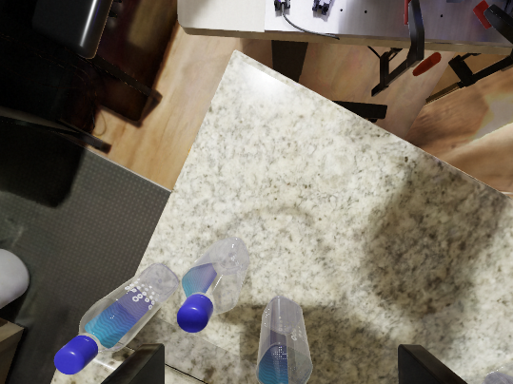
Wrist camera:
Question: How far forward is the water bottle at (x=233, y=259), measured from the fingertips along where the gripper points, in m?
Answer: roughly 0.198 meters

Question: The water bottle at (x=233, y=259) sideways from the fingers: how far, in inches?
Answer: left by 2.0 inches

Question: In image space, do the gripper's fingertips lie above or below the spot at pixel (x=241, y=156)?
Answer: below

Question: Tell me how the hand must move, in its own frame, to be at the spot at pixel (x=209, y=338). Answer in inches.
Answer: left by 4.6 inches, down by 6.7 inches, forward by 13.1 inches

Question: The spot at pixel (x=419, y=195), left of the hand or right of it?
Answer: right

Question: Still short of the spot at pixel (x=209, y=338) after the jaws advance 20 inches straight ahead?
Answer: no

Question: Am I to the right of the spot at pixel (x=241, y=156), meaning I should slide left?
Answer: yes

